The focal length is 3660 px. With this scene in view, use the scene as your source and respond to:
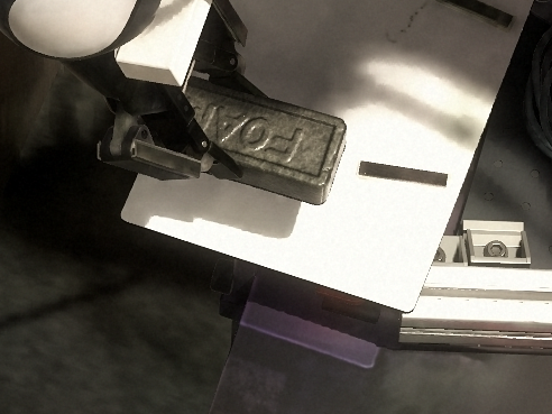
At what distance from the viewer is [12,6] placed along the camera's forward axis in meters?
1.990

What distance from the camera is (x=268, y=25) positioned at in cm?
242.3

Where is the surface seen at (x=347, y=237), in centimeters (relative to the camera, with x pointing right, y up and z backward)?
(4.6, -1.9, -234.9)

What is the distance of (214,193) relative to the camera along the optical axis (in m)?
2.365

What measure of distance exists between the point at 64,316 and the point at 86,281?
0.041 m

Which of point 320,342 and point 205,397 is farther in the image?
point 205,397

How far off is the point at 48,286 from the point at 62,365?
0.079 metres

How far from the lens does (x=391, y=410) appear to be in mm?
2355

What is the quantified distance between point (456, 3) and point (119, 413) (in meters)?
0.932

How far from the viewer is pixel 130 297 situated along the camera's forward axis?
331.5 centimetres

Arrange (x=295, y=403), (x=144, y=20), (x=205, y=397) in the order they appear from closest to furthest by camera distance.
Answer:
(x=144, y=20)
(x=295, y=403)
(x=205, y=397)

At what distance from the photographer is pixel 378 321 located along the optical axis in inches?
93.86

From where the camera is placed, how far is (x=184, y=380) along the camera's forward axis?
10.759 feet

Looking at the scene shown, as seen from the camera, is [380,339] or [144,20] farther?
[380,339]

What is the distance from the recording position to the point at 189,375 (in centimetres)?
328.2

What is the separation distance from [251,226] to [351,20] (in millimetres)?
166

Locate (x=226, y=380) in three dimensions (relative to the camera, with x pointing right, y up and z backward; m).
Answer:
(-0.032, -0.112, -2.362)

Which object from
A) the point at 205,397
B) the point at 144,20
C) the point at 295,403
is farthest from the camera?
the point at 205,397

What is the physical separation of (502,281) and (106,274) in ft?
3.371

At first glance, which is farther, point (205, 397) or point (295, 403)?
point (205, 397)

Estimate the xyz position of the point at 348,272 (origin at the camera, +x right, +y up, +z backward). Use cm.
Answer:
(4.6, -4.2, -233.7)

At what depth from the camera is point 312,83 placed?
2.402m

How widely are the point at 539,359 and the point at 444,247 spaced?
0.316 feet
